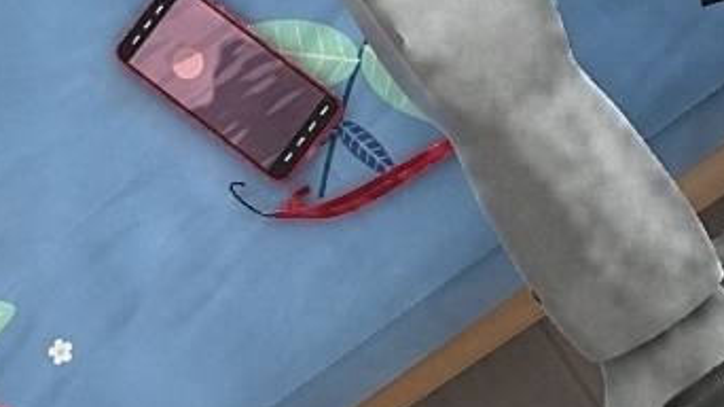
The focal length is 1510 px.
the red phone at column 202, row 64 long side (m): 0.165
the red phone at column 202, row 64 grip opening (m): 0.076
